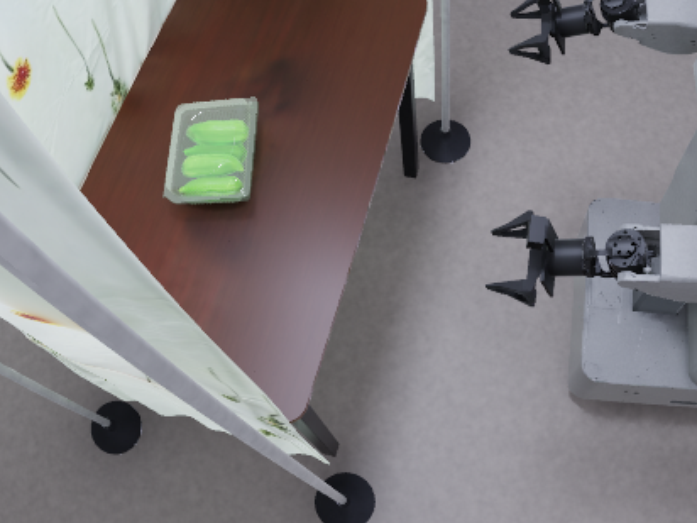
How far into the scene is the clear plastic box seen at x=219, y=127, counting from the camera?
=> 1.37 m.
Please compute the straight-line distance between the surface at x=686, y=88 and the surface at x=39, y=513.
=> 2.45 m.
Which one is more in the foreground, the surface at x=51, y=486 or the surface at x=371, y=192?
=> The surface at x=371, y=192.
